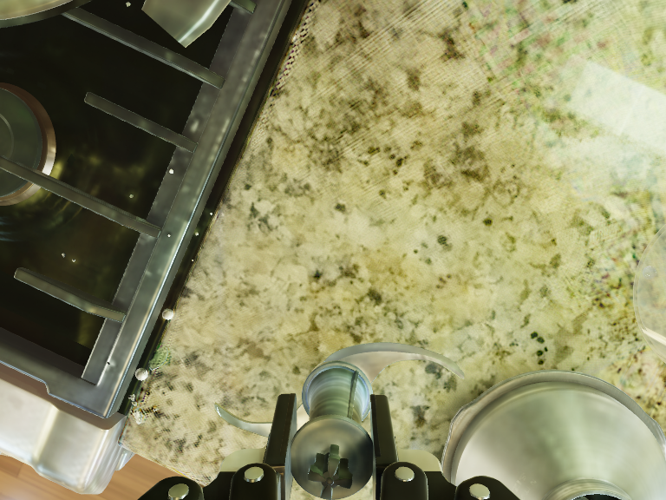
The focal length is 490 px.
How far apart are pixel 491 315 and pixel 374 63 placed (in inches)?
7.11

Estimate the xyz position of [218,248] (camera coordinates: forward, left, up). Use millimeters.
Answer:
(331, 77, 1)

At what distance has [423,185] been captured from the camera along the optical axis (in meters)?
0.318

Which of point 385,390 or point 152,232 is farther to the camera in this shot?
point 385,390

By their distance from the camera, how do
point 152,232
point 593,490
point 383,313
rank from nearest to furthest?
point 593,490
point 152,232
point 383,313

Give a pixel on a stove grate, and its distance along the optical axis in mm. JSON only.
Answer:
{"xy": [136, 321], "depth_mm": 315}

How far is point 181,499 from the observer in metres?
0.122

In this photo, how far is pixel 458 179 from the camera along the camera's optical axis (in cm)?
31.6

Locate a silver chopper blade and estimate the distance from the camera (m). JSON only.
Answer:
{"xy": [338, 388], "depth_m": 0.184}

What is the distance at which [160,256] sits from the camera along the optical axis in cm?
31.0

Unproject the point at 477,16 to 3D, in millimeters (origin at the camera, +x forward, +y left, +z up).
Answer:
(307, -91, 147)

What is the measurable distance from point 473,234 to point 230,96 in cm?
17.6

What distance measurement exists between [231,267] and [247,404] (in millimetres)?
95

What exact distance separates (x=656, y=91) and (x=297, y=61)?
0.228 m

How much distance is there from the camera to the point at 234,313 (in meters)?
0.334

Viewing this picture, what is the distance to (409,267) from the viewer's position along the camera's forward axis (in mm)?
323

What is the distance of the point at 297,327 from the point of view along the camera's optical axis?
0.332 m

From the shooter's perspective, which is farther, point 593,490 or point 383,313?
point 383,313

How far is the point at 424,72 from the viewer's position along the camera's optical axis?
0.312 meters
